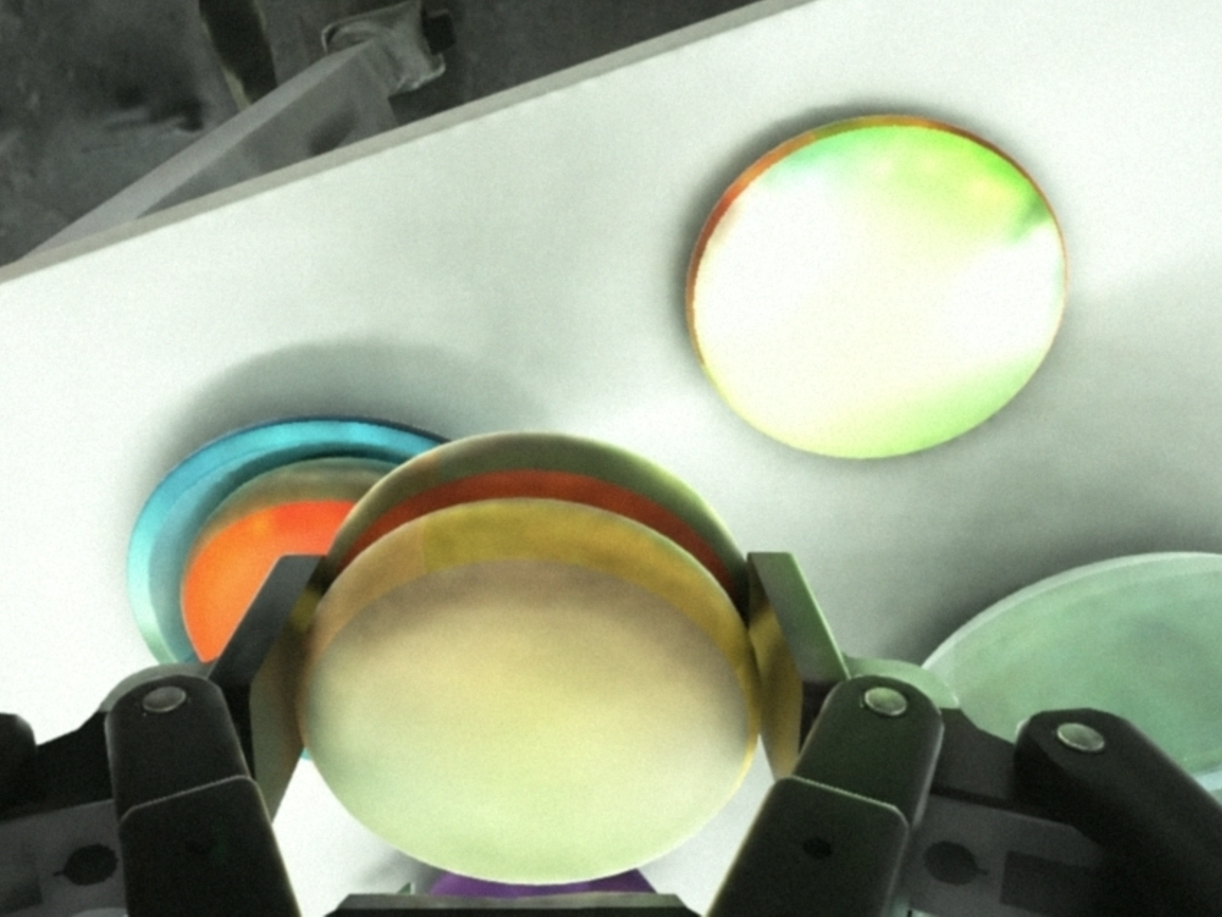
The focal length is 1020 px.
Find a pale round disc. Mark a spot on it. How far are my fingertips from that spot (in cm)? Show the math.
Where the fingertips would meet: pixel (538, 591), depth ≈ 16.2 cm
Pale round disc: pixel (791, 320), depth ≈ 19.5 cm
Forward = object depth - fingertip depth = 19.5 - 16.2 = 3.3 cm
Right of the fingertips ≈ 4.8 cm
Down from the fingertips ≈ -4.4 cm
Distance = √(forward² + right² + down²) = √(3.3² + 4.8² + (-4.4)²) = 7.3 cm
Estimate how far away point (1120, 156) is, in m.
0.190
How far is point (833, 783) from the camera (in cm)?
9.6
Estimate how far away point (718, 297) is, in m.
0.193
